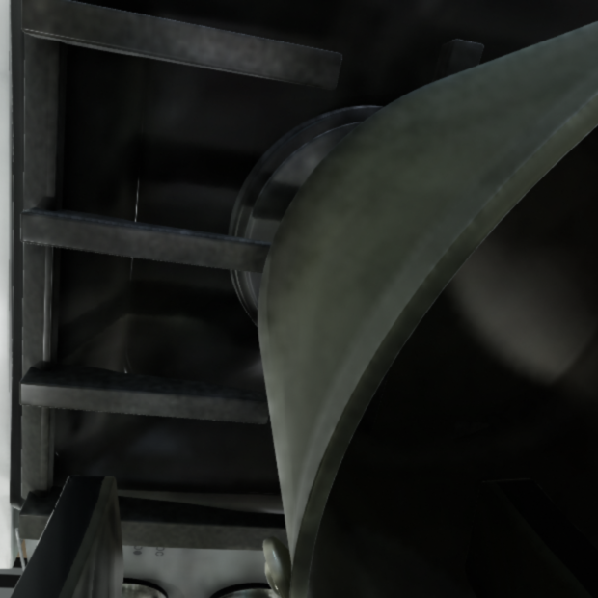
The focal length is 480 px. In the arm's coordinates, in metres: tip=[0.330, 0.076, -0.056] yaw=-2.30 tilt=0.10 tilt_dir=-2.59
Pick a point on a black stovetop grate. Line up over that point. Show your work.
Black stovetop grate: pixel (214, 52)
Where the gripper would land: (274, 434)
Error right in the image ≈ -0.007 m
Error up in the image ≈ 0.083 m
Image right, in the arm's axes = (cos(yaw), sin(yaw)) = (cos(-2.30), sin(-2.30)) = (-0.666, -0.746)
Image up, in the arm's axes = (-sin(yaw), cos(yaw)) = (0.746, -0.666)
Move = error right × image right + error up × image up = -0.007 × (-0.666, -0.746) + 0.083 × (0.746, -0.666) = (0.067, -0.050) m
Target = tip + move = (0.330, 0.076) + (0.067, -0.050) = (0.397, 0.026) m
Distance to move = √(0.067² + (-0.050)²) = 0.084 m
Already lined up (within 0.02 m)? 0.084 ≥ 0.02, so no
